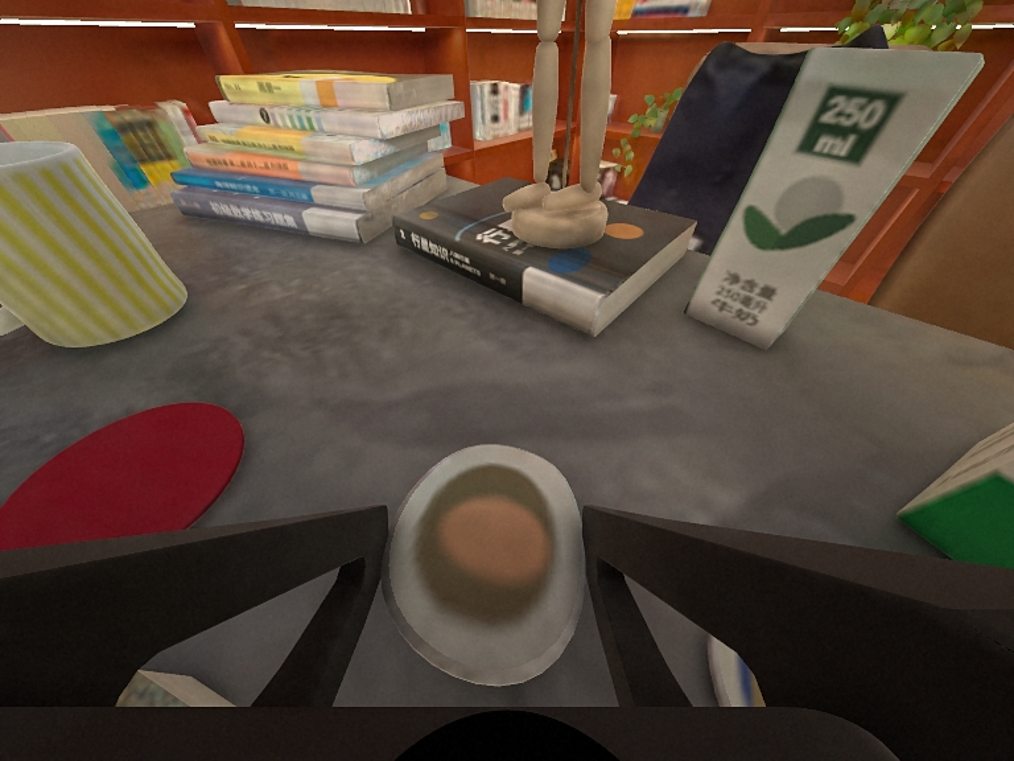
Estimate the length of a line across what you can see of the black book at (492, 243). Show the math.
Actual size ≈ 22.6 cm
Edges: (390, 220), (655, 280)
Apparent size = sqrt((655 - 390)^2 + (280 - 220)^2) = 272 px
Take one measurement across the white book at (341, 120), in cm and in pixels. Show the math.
Actual size ≈ 26.4 cm
Edges: (215, 120), (455, 120)
Apparent size = 455 - 215 = 240 px
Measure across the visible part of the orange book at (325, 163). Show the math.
Actual size ≈ 22.3 cm
Edges: (190, 163), (401, 163)
Apparent size = 401 - 190 = 211 px
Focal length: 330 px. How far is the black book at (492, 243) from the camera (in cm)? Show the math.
Depth = focal length * actual size / apparent size = 330 * 22.6 / 272 = 27.4 cm
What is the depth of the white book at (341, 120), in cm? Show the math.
Depth = focal length * actual size / apparent size = 330 * 26.4 / 240 = 36.3 cm
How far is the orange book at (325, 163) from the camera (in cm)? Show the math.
Depth = focal length * actual size / apparent size = 330 * 22.3 / 211 = 34.9 cm
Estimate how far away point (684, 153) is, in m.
0.651
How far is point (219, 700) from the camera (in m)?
0.095
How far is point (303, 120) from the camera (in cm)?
33.3
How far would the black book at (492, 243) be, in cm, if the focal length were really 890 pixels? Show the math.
Depth = focal length * actual size / apparent size = 890 * 22.6 / 272 = 73.9 cm
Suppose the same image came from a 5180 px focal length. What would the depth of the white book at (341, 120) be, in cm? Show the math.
Depth = focal length * actual size / apparent size = 5180 * 26.4 / 240 = 569.8 cm
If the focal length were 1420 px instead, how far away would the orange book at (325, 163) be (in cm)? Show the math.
Depth = focal length * actual size / apparent size = 1420 * 22.3 / 211 = 150.1 cm
